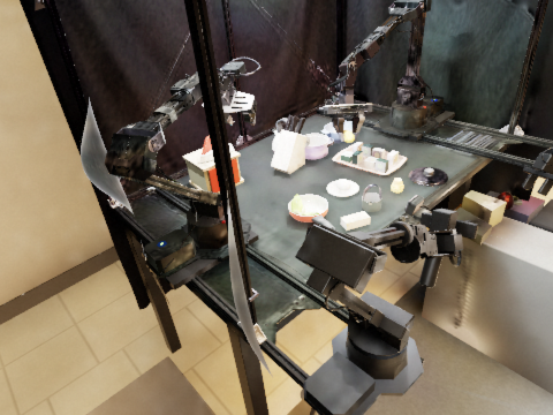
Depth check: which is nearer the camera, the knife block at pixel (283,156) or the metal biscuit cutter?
For the knife block at pixel (283,156) versus the metal biscuit cutter, closer to the camera is the metal biscuit cutter.

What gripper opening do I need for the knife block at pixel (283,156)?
The knife block at pixel (283,156) is roughly 0.11 m across.

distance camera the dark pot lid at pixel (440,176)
The depth of the dark pot lid at pixel (440,176) is 1.23 m.

